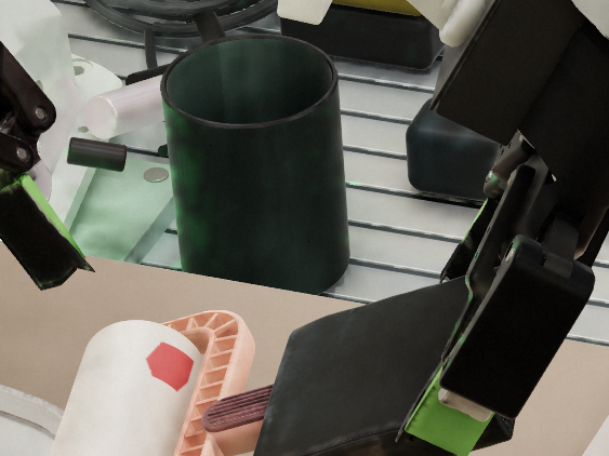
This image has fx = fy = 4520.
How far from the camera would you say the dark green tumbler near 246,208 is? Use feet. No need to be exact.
7

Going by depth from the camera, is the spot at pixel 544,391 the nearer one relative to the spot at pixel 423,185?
Yes.

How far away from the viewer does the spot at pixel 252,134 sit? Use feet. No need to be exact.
7

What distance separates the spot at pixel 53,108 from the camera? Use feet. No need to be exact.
5

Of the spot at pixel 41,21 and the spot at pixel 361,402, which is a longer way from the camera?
spot at pixel 41,21

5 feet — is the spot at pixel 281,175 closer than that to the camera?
No.

